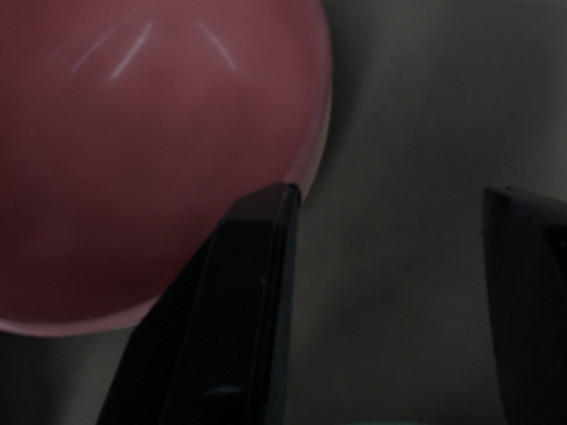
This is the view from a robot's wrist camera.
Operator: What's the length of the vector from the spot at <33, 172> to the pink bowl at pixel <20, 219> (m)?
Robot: Close to 0.019 metres.
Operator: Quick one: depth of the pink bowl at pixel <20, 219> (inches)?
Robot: It's 8.3 inches away.
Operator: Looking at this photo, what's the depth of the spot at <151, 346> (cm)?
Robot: It's about 6.7 centimetres away.
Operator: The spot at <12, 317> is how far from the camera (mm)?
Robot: Its depth is about 156 millimetres.
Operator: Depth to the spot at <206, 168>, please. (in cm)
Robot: Estimated at 21.5 centimetres.
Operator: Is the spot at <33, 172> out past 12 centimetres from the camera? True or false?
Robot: true
